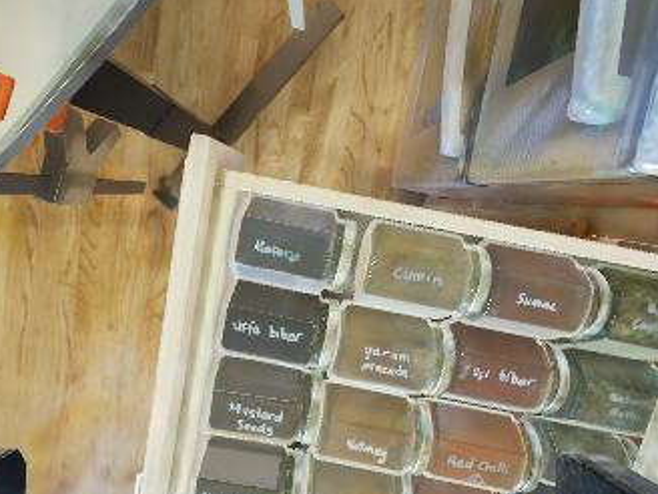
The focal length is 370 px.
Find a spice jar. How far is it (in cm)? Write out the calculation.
Location: (233, 386)
Opposite edges: (204, 391), (308, 408)
Size in pixels = √((308 − 204)² + (408 − 391)²) = 105 px
True size ≈ 9.2 cm
Distance from the camera = focal length × true size / size in pixels = 370 × 9.2 / 105 = 32.4 cm
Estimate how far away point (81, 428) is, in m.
1.26
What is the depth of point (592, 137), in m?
0.29
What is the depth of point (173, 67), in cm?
106.9
